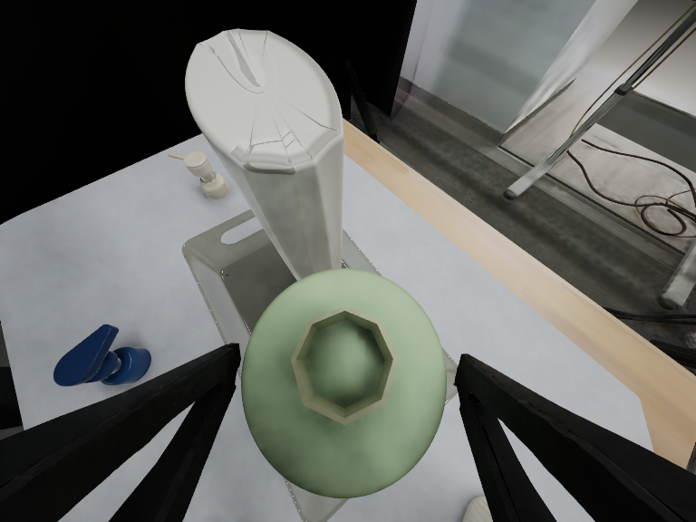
The depth of the white container near 297,192 is 82mm.
Of the spot at 437,241 and the spot at 603,176, the camera is closer to the spot at 437,241.
The actual distance between the green bottle near 313,350 and the spot at 652,333 is close to 1426mm.
From the lens, the green bottle near 313,350 is about 78mm away.
